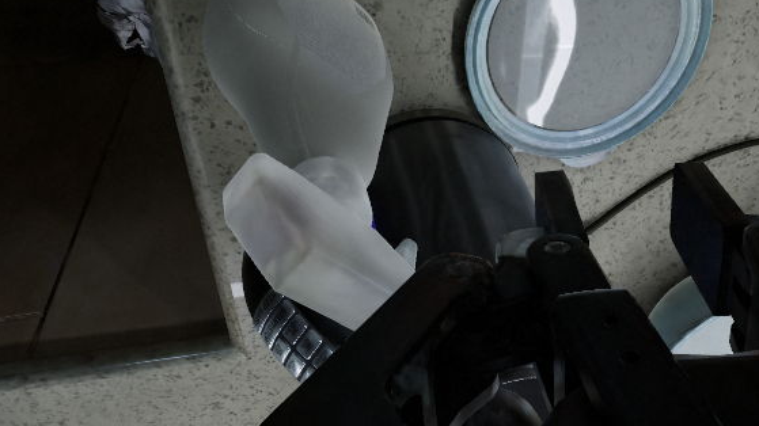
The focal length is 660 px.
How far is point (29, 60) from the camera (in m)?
1.21
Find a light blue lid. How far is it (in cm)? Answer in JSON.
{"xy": [596, 75], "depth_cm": 50.8}
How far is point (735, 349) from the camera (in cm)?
13.1
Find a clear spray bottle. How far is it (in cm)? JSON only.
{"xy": [288, 79], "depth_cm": 28.7}
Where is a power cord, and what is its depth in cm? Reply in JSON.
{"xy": [704, 158], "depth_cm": 58.1}
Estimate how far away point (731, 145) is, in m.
0.58
